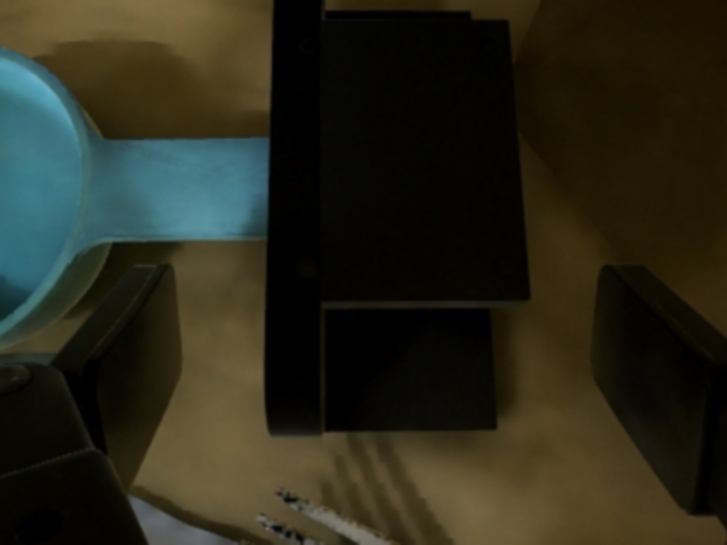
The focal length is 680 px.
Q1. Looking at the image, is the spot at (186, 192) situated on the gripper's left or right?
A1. Left

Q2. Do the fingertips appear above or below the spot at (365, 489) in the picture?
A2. Above

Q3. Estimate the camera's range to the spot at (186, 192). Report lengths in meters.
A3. 0.142 m

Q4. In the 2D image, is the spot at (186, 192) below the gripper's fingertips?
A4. No

